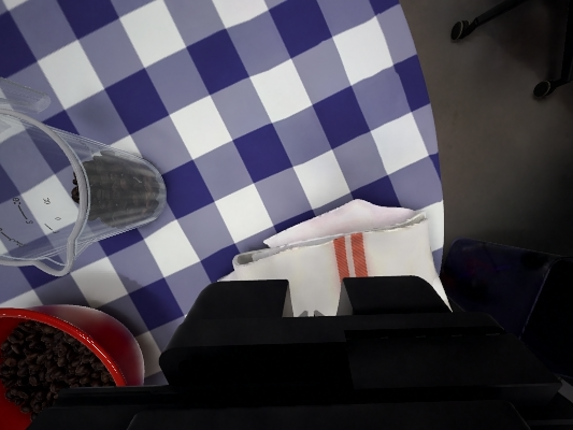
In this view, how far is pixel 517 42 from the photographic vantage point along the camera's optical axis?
775mm

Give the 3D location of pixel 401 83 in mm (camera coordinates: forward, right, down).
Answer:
(179, 105, -118)

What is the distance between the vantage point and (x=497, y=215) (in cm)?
85.7

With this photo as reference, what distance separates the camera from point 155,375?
231 mm

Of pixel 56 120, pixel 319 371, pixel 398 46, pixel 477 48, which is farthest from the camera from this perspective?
pixel 477 48

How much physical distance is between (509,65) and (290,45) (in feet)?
3.948

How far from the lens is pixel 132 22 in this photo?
19.4cm

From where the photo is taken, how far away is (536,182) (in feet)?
2.709

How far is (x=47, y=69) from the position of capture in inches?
8.06

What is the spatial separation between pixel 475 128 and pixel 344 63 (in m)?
1.029

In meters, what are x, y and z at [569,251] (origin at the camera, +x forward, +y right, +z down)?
(0.844, 1.309, 0.166)

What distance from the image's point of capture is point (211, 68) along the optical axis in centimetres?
19.2

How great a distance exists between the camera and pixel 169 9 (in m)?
0.190

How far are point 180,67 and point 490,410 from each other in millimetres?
257

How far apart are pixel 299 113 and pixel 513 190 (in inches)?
46.98

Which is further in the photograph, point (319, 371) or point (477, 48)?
point (477, 48)

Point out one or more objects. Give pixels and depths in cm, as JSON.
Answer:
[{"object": "clear plastic measuring cup", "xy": [2, 140], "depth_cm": 14.4}]

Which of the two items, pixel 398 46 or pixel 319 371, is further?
pixel 398 46
